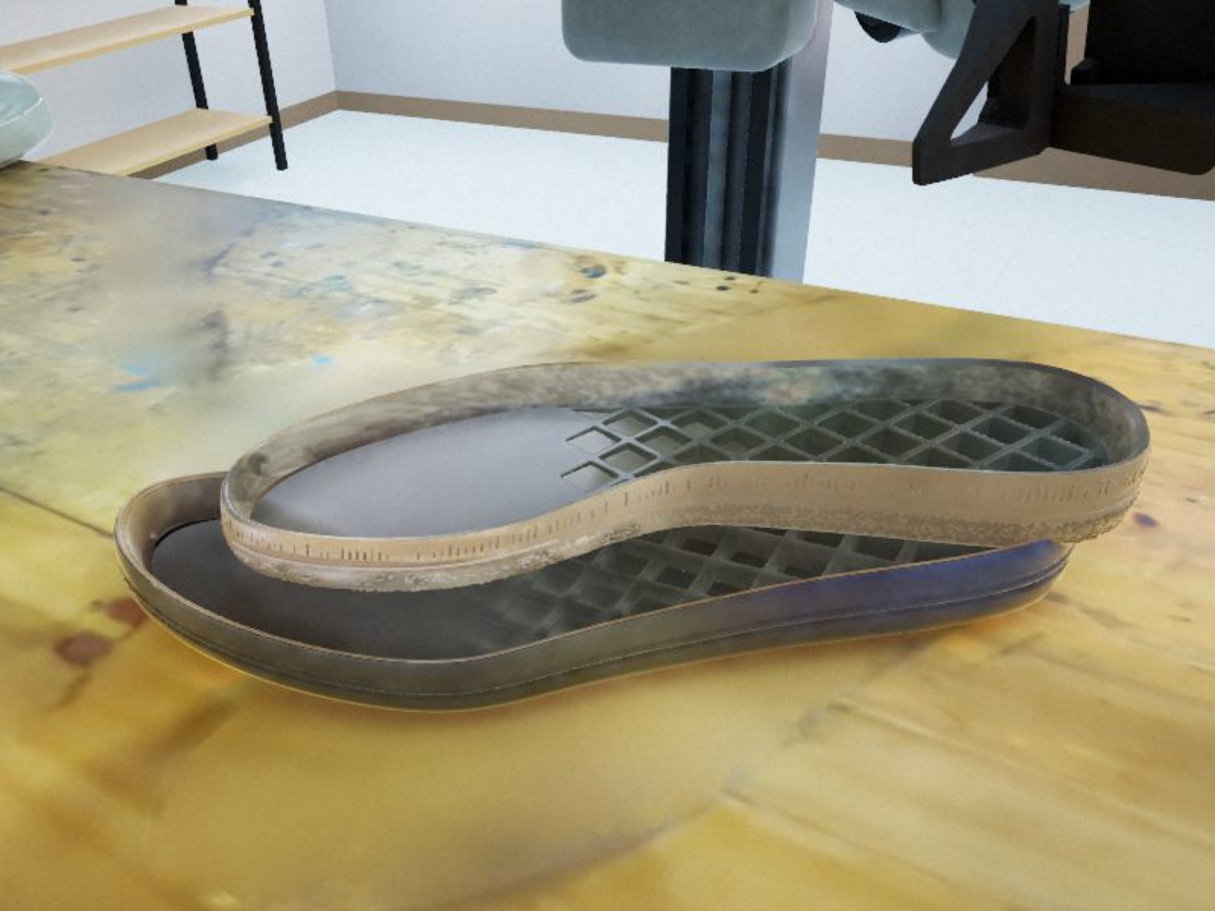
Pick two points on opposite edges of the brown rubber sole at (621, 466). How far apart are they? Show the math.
Physical span: about 26.5 cm
Opposite edges: (220, 495), (1149, 429)
Span in the image = sqrt((1149 - 220)^2 + (495 - 429)^2) = 931 px
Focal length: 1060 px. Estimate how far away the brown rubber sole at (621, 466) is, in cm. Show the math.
Distance from the camera = focal length * physical span / span in the image = 1060 * 26.5 / 931 = 30.2 cm
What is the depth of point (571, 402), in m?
0.346
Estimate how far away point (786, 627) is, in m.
0.277
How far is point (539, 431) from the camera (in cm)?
33.5
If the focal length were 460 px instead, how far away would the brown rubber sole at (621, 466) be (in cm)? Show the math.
Distance from the camera = focal length * physical span / span in the image = 460 * 26.5 / 931 = 13.1 cm
